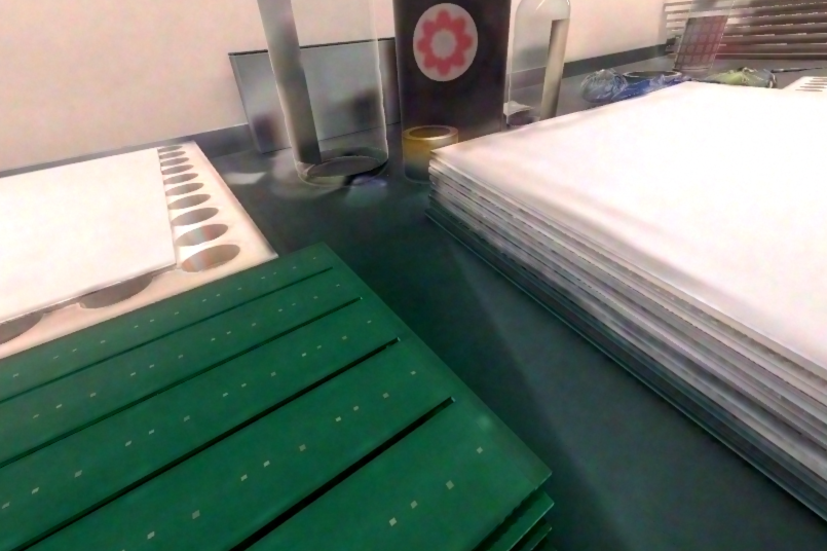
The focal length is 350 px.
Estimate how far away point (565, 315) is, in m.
0.16
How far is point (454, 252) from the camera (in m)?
0.23
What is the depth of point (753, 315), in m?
0.10
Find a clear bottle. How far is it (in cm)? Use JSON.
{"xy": [541, 46], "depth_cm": 38.5}
